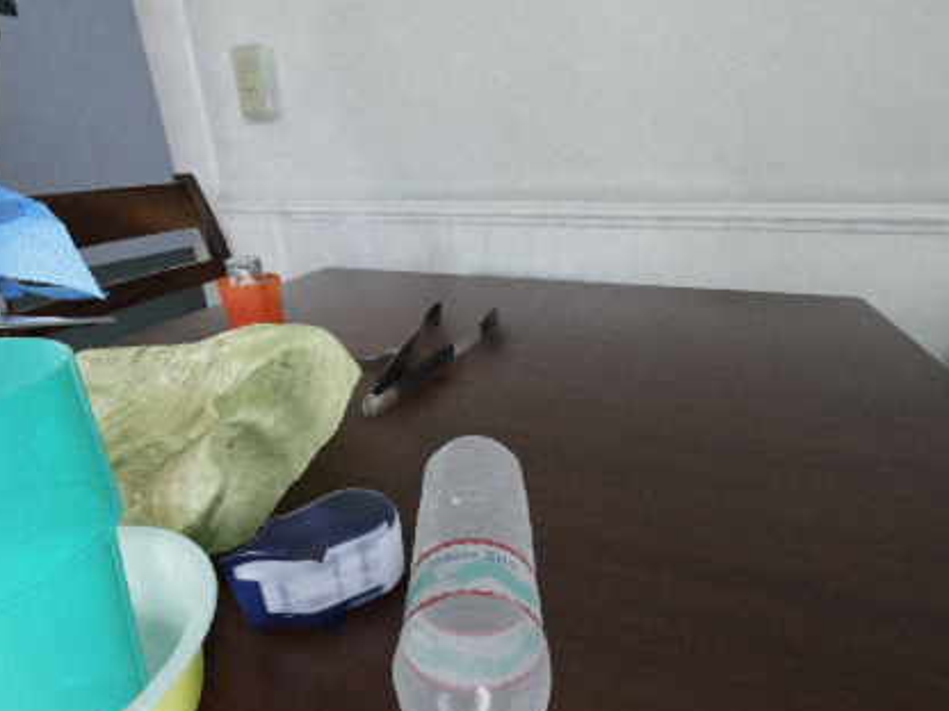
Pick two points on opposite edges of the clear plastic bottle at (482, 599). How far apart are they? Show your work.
Physical size: about 5.8 cm
Opposite edges: (406, 599), (540, 599)
Size in the image = 540 - 406 = 134 px
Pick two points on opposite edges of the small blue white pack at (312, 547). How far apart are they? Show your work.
Physical size: about 6.2 cm
Opposite edges: (294, 510), (346, 613)
Size in the image = sqrt((346 - 294)^2 + (613 - 510)^2) = 115 px
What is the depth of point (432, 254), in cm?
102.7
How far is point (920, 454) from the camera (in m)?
0.39
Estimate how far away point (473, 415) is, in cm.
47.2
